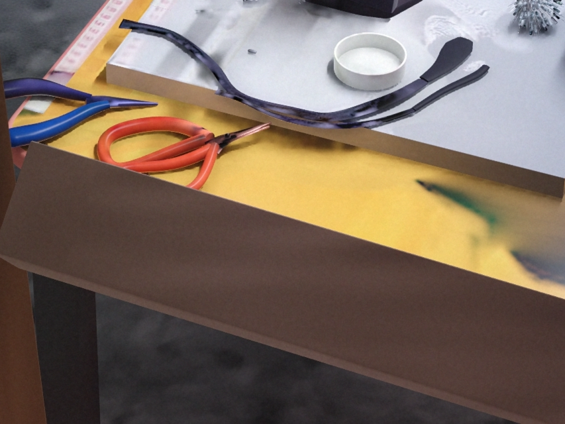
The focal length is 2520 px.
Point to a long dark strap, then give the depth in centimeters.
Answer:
[457, 50], 180.1 centimeters

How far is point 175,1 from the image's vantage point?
6.055ft

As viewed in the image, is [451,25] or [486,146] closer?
[486,146]

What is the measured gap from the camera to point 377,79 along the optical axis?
1.76m

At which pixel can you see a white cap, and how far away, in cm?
[386,56], 179.5 cm

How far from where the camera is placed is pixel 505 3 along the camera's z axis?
1.85 metres

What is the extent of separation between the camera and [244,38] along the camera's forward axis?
1812 millimetres

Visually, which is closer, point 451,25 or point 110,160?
point 110,160

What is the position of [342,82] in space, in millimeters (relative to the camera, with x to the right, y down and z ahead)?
(42, -91, 1774)

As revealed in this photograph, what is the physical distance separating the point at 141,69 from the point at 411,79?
0.19 metres

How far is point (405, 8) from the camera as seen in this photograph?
1.84 meters

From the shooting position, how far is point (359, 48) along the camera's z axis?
5.910 feet

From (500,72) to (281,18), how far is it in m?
0.17

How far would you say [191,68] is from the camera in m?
1.78

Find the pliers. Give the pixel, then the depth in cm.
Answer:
(38, 88), 177.3 cm

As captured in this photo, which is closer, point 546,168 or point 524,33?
point 546,168

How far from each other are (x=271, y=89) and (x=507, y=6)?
0.668 feet

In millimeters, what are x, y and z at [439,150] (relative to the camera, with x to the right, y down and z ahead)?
(107, -42, 1721)

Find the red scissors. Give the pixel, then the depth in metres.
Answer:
(196,140), 1.731 metres

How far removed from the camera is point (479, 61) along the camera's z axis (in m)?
1.80

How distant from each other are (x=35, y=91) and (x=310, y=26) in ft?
0.68
